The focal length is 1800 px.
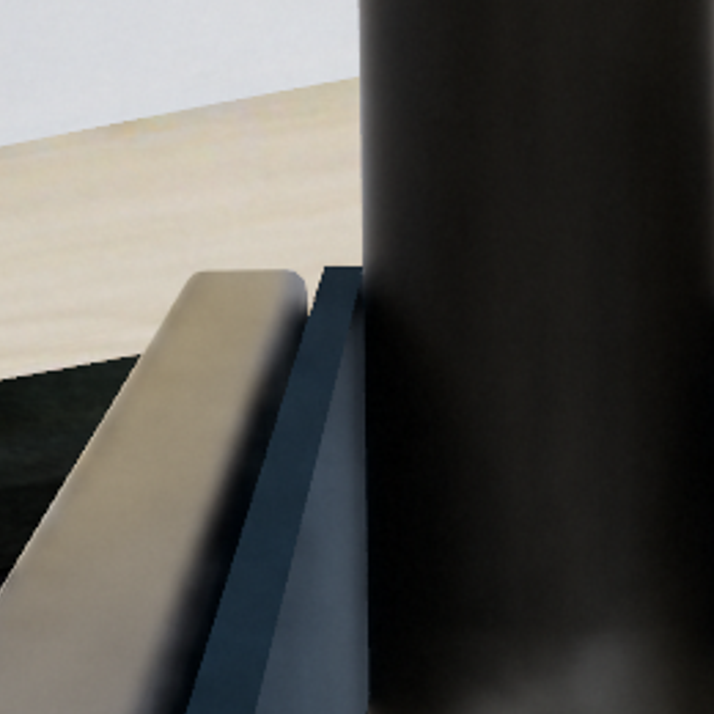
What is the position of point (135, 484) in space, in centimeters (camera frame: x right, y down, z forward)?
(-0.8, 0.5, 6.8)

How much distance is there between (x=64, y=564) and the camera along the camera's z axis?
2.45 inches

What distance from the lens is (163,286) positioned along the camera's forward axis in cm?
45.0

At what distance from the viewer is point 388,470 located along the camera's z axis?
88 millimetres

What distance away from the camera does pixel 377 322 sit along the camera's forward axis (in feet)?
0.292

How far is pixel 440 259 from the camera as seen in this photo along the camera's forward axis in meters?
0.085

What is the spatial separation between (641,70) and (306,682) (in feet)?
0.117

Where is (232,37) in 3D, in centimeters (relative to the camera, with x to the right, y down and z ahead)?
(-2.4, -6.1, 35.8)

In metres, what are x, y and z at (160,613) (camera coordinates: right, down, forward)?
(-0.006, 0.008, 0.059)

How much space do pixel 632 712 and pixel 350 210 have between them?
0.352 m

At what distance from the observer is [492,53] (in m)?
0.084

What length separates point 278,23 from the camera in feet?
1.167

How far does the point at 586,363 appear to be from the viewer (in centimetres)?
8.3

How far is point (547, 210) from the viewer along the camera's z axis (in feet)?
0.274
